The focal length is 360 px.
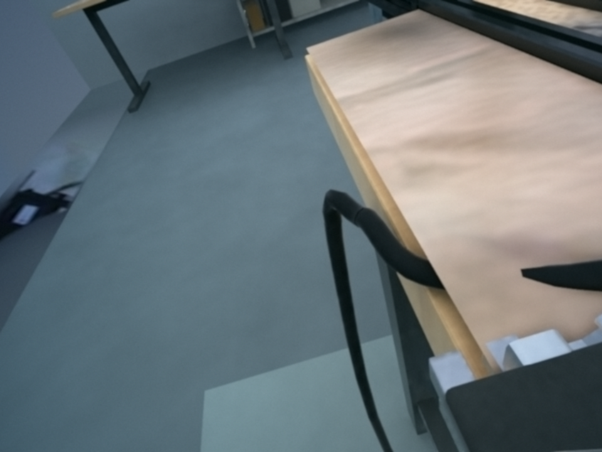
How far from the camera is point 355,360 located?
249 mm

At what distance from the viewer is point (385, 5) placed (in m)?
0.372

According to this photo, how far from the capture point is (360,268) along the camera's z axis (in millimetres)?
1091

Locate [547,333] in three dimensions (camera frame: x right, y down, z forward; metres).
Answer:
(0.051, 0.022, 0.073)

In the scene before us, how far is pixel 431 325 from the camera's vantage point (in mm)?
125

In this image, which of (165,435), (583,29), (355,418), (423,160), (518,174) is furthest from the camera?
(165,435)

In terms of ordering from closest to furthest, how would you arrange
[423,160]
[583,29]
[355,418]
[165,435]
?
[423,160] < [583,29] < [355,418] < [165,435]

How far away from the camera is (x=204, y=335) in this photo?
1.072 meters

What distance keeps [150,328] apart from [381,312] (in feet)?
2.392

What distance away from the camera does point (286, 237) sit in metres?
1.288

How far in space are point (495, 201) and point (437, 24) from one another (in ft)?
0.647

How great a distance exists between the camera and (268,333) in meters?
1.014

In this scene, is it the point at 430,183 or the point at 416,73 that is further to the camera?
the point at 416,73

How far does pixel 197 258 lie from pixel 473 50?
1.252m

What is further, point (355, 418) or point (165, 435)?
point (165, 435)

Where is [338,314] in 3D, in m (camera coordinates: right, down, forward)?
(0.105, 0.247, 0.996)

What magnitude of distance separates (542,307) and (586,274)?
0.014m

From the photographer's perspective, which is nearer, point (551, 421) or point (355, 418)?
point (551, 421)

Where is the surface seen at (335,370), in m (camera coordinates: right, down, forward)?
(0.085, 0.357, 0.882)

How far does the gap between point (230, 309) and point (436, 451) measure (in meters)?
0.709

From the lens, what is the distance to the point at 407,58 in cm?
22.6

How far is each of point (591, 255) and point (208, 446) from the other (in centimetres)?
94.4

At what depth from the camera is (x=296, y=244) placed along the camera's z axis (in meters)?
1.246
